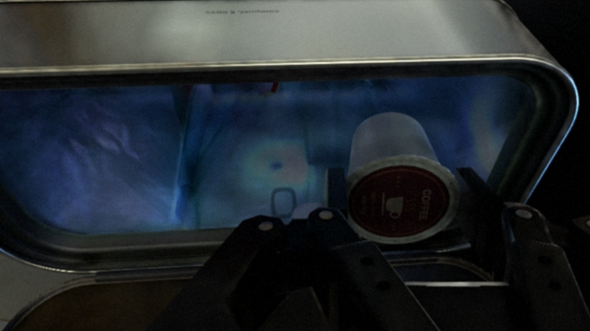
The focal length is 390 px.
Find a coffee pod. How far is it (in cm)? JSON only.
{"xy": [380, 178], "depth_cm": 15.4}
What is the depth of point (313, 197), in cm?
22.0
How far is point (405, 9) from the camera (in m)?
0.14
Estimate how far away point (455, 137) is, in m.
0.23
